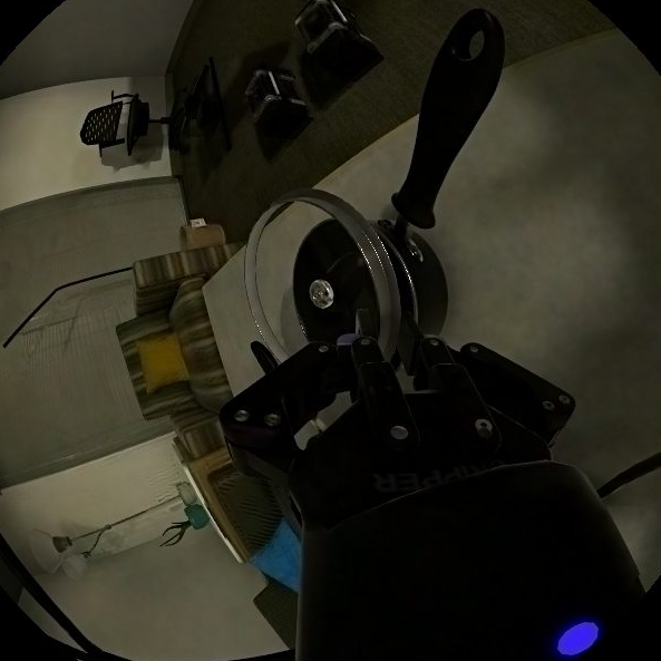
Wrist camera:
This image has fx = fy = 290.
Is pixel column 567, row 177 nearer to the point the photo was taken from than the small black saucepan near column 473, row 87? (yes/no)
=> no
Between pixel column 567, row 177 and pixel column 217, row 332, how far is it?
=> 32.1 in
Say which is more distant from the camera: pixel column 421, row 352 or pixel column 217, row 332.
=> pixel column 217, row 332
